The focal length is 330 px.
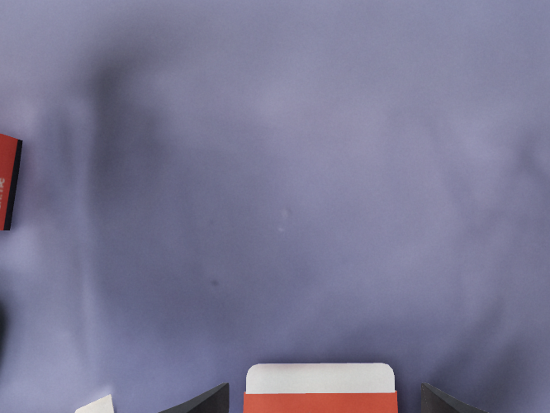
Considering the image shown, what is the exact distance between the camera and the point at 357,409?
0.175 metres

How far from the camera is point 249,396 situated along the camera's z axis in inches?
7.33

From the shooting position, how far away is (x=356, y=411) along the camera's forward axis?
6.89 inches

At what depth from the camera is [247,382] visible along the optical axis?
7.35 inches

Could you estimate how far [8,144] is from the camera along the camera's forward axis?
0.215 metres

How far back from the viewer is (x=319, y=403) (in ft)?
0.587

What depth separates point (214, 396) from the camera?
0.151 meters
